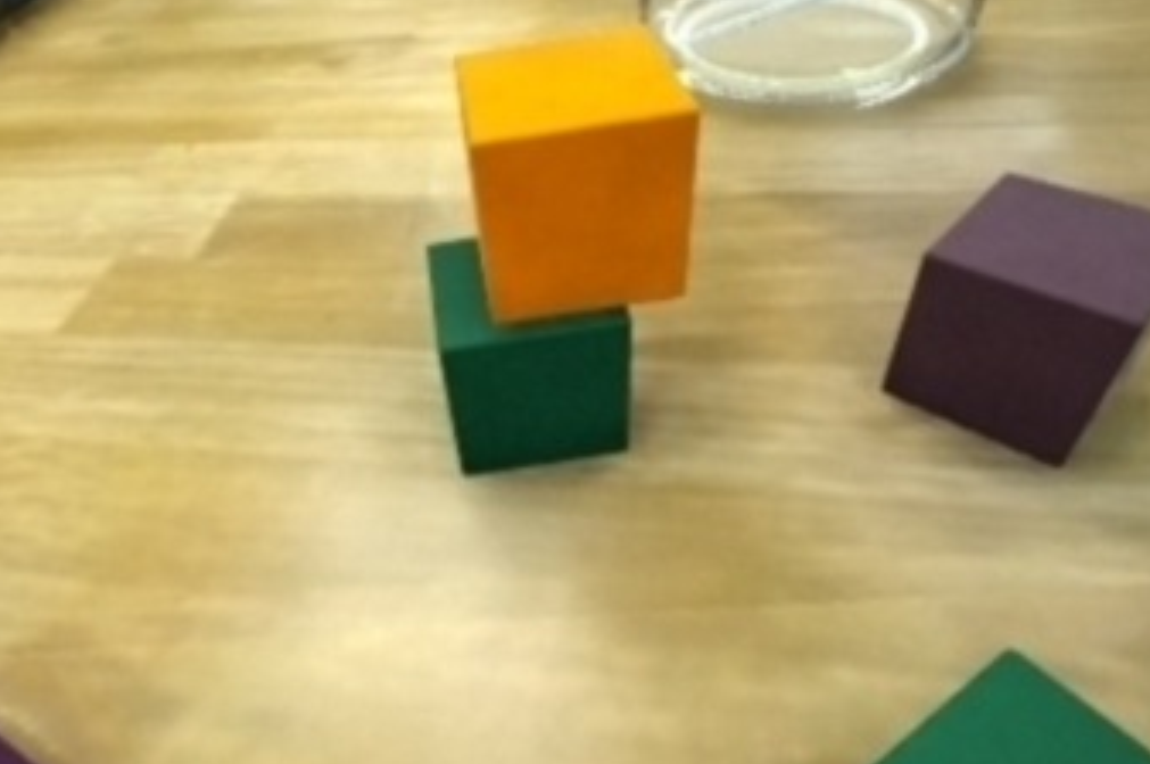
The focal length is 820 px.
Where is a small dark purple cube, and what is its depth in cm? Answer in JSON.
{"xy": [991, 332], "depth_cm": 10.8}
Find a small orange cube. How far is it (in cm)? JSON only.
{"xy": [626, 165], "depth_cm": 9.3}
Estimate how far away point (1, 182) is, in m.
0.217
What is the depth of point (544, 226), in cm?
9.8
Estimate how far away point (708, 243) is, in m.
0.160
